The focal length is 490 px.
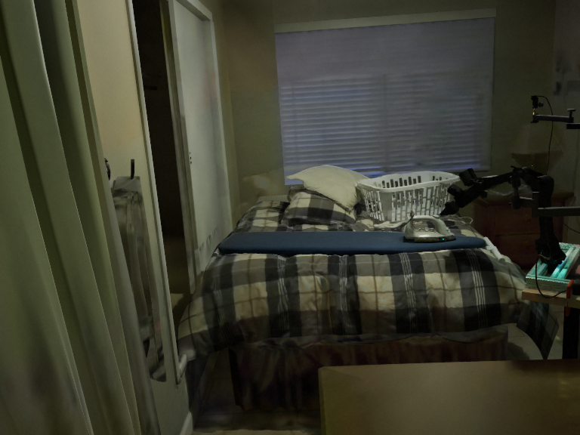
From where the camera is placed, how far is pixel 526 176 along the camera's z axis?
1.934m

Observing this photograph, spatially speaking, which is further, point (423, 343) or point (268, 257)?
point (268, 257)

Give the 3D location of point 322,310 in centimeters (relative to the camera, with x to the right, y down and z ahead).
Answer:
(15.0, 42.3, 224.8)

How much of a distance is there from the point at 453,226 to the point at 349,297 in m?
0.872

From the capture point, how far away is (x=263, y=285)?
227.0 cm

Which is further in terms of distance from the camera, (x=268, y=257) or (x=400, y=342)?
(x=268, y=257)

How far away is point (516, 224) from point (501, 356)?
198.0cm

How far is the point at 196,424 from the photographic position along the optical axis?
2.316 metres

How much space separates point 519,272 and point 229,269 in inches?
53.16

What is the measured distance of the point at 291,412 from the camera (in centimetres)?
235.2

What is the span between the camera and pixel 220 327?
7.454 ft

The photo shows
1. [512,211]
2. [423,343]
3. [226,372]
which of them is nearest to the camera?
[423,343]

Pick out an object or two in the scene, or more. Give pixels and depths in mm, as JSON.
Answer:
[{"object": "cream pillow", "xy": [336, 185], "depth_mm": 3140}, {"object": "iron", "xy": [412, 232], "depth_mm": 2441}, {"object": "blue ironing board", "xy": [345, 242], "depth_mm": 2489}, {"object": "white laundry basket", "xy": [385, 196], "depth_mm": 2921}, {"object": "plaid comforter", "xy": [329, 283], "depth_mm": 2239}]

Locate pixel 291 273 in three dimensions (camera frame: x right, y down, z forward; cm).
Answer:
(0.5, 25.9, 226.5)

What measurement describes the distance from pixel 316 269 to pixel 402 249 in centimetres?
43.1

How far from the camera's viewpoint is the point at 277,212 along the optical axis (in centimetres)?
331.8

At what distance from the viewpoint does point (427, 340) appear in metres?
2.157

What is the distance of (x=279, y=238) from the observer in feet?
8.633
